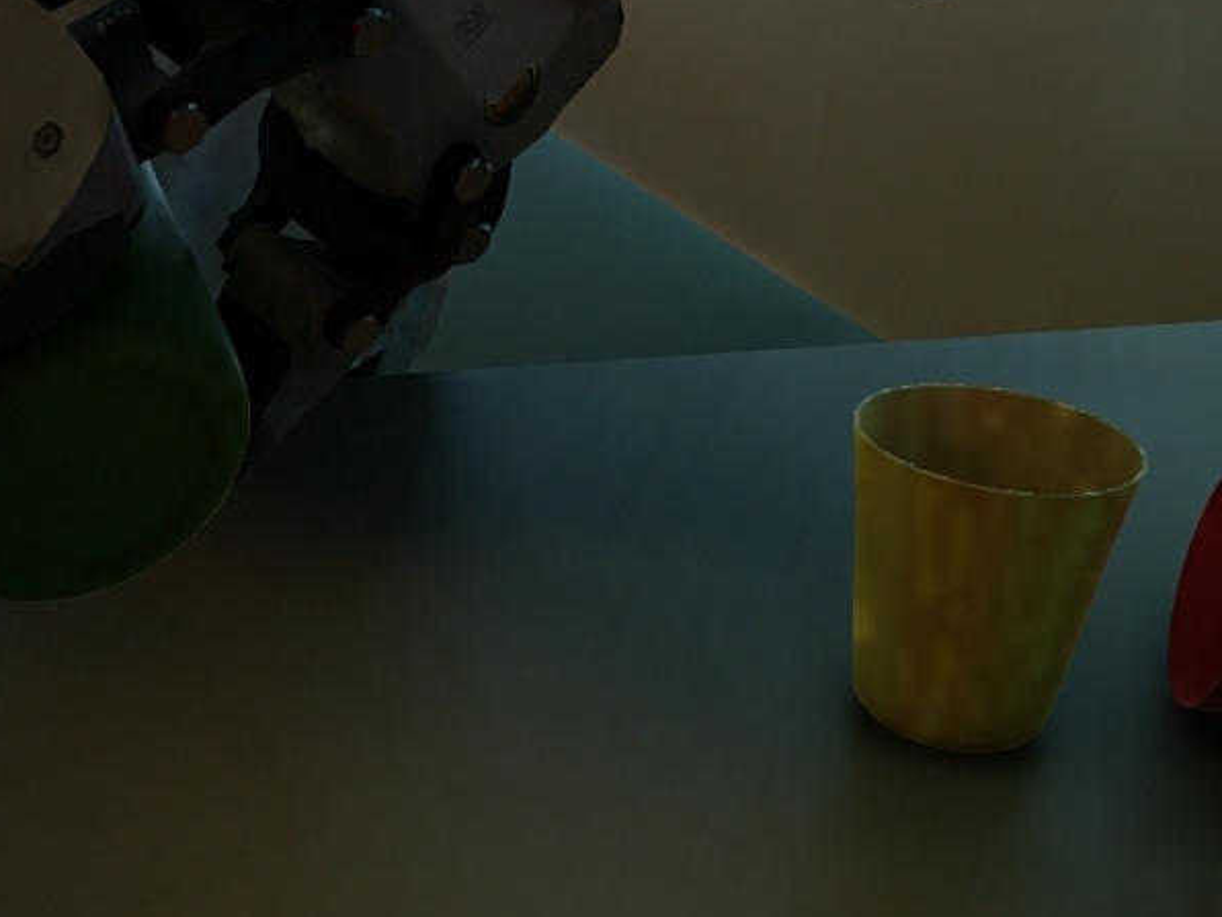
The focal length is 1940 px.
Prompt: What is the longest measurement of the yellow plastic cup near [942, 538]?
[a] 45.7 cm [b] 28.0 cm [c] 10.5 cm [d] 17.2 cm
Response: c

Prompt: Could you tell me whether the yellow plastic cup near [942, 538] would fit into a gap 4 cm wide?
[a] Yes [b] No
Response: b

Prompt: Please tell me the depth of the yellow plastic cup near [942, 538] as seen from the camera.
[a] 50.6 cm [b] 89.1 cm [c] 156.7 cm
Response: a

